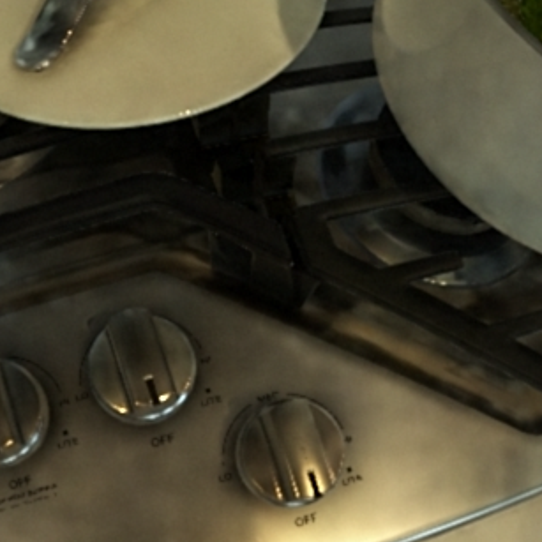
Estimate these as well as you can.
Pixel <364, 519> has a depth from the camera of 27.8 cm.
Of pixel <115, 196> and pixel <36, 262>, the more remote from the camera is pixel <36, 262>.
From where the picture was taken, pixel <120, 172> is about 36.1 cm away.
The distance between the lens and pixel <168, 498> is 27.0 cm.
The picture puts pixel <403, 401> at a depth of 29.8 cm.
